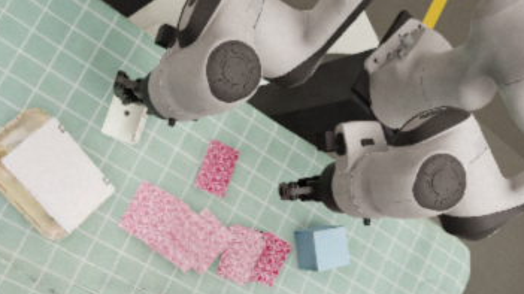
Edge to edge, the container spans 0.10 meters.
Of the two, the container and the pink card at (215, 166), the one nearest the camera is the container.
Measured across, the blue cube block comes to 0.10 meters.
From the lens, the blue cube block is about 1.32 meters away.
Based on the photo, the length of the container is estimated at 0.14 meters.
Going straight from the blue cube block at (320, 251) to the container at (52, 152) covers 0.48 meters.
